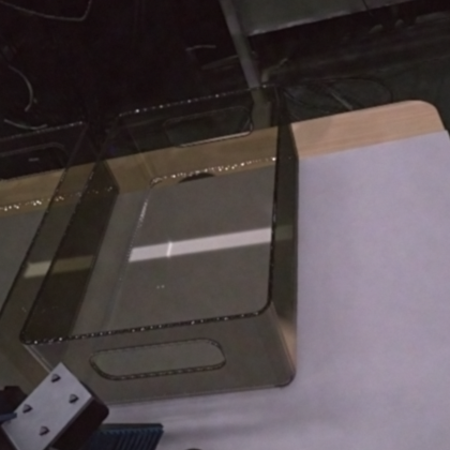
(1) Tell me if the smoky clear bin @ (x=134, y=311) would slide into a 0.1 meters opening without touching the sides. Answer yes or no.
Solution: no
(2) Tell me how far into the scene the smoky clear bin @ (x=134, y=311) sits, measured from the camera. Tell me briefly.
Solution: Maybe 0.439 meters.
